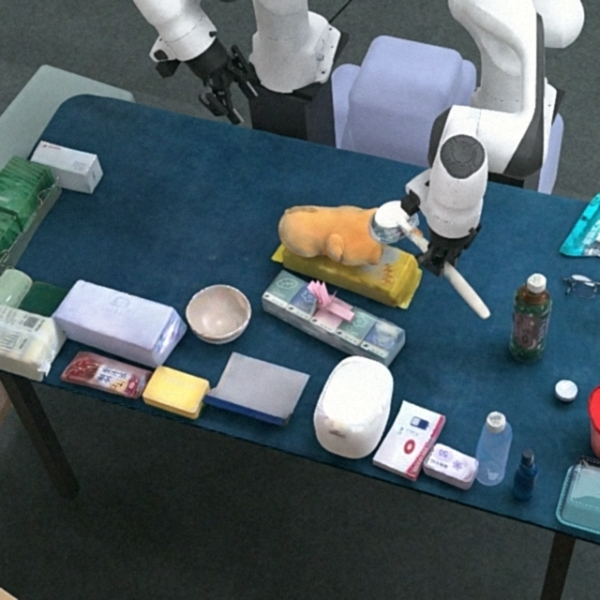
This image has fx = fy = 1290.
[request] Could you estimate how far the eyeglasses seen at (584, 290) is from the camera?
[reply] 8 ft
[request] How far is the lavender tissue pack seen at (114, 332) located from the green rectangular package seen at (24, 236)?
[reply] 1 ft
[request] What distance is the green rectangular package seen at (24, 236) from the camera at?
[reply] 8 ft
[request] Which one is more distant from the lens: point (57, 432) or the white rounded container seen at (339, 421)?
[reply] Point (57, 432)
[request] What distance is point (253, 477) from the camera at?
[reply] 10 ft
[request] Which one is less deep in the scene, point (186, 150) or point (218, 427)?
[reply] Point (218, 427)
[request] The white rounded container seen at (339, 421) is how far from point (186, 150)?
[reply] 3 ft
